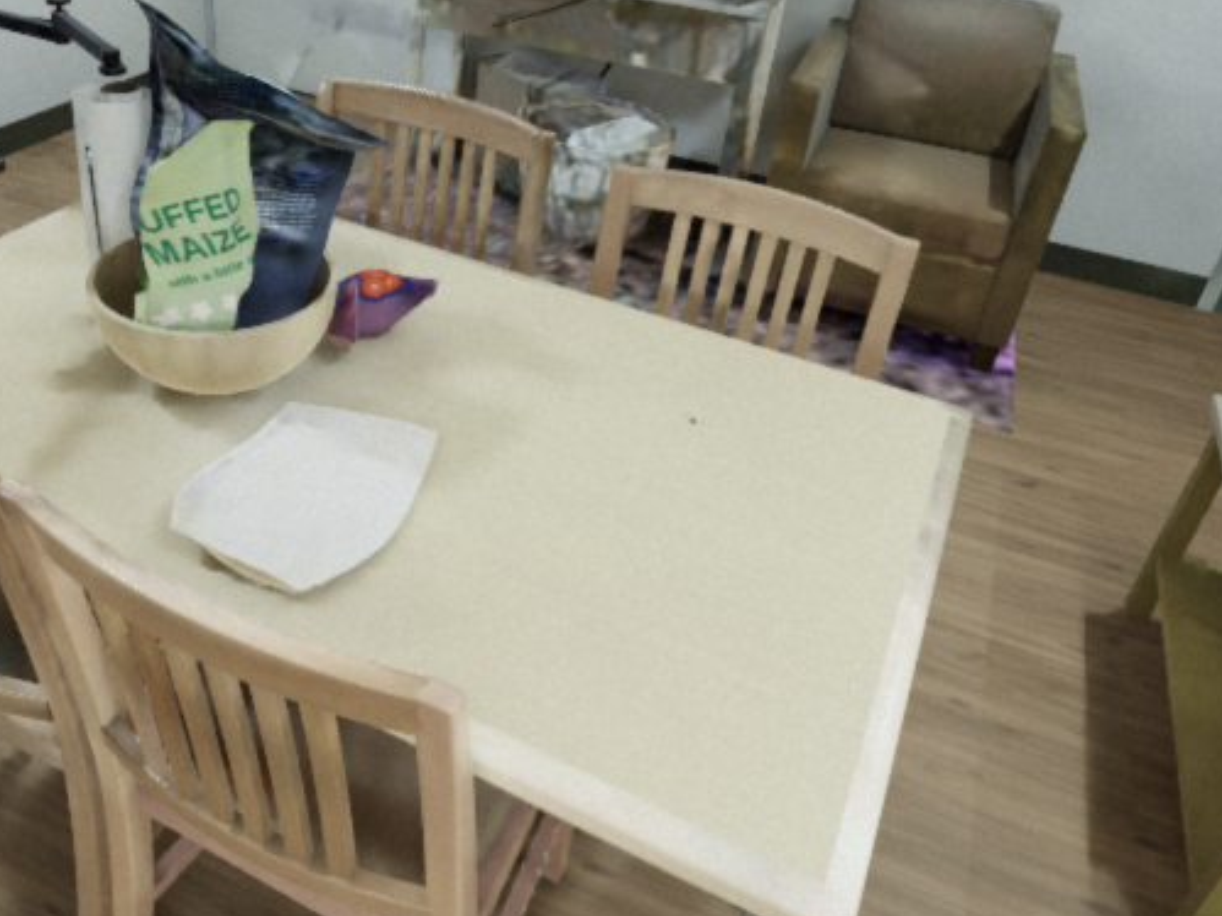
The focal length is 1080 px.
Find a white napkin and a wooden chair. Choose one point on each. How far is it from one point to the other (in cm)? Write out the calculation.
White napkin: at (358, 495), depth ≈ 109.8 cm
Wooden chair: at (449, 116), depth ≈ 188.1 cm
Gap in the image plane ≈ 55.3 cm
Depth gap = 188.1 - 109.8 = 78.3 cm
Straight-line distance = √(gap in the image plane² + depth gap²) = √(55.3² + 78.3²) = 95.9 cm
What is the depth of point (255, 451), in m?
1.123
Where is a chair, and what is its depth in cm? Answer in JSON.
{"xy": [277, 721], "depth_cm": 88.1}
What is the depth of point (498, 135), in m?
1.838
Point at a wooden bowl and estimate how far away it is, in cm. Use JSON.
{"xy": [199, 366], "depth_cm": 114.8}
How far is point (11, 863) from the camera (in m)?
1.567
